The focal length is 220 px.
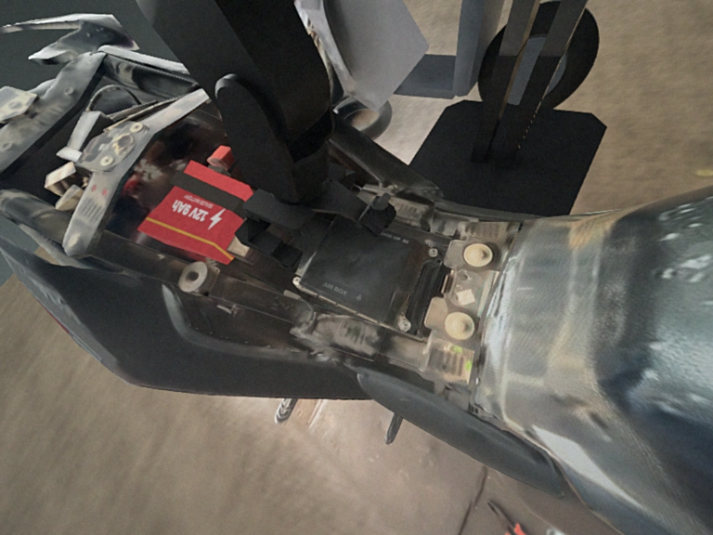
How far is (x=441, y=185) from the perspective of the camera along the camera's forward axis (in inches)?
34.86

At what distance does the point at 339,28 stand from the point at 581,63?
114.9 centimetres

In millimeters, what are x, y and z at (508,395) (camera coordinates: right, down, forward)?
(121, 102, 174)

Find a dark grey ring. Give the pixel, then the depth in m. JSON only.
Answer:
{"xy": [382, 118], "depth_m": 1.369}

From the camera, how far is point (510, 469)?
0.225 meters

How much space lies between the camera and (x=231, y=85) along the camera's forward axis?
0.410 feet

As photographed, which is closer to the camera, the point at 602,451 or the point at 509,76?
the point at 602,451

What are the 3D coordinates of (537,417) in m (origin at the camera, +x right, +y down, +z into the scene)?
(0.134, 0.111, 0.160)

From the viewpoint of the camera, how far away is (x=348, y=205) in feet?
0.693

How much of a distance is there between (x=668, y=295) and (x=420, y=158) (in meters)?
1.010

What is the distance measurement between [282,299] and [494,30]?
154.4 centimetres

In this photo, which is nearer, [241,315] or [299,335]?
[299,335]

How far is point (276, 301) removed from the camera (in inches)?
10.21

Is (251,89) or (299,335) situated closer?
(251,89)

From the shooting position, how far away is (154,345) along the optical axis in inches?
8.52

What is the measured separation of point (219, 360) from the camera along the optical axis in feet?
0.737

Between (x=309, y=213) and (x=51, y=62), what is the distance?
15.24 inches

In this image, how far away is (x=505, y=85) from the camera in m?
0.623
